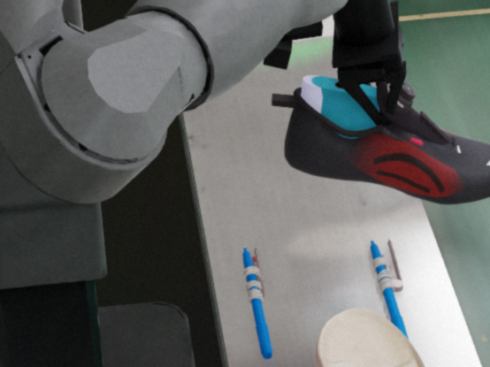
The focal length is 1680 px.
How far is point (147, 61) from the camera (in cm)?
126.2
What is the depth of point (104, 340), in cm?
237.8
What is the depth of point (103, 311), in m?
2.432
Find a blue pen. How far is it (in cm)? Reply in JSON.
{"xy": [386, 285], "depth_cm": 165.3}
